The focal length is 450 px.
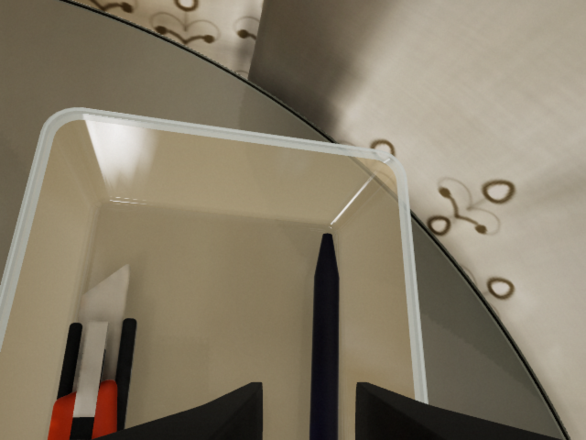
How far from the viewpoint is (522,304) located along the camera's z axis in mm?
188

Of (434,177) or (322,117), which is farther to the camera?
(322,117)

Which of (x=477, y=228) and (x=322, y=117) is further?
(x=322, y=117)

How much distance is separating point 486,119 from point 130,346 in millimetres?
139

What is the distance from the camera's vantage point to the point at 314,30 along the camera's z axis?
6.59 inches

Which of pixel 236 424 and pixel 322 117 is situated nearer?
pixel 236 424

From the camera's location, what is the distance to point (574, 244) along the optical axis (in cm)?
15.3

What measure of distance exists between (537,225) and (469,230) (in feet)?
0.11

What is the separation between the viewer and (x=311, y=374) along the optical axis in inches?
6.31

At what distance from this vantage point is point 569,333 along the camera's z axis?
173 millimetres

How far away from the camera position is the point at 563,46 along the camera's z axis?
11.4cm

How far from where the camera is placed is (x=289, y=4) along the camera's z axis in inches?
6.40

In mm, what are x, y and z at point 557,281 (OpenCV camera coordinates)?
(98, 23, 167)

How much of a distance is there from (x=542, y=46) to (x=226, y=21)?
157 mm

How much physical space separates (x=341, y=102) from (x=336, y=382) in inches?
4.59

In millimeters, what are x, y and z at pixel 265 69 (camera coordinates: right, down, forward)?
(-13, -71, 213)

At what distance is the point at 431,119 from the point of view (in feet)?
0.56
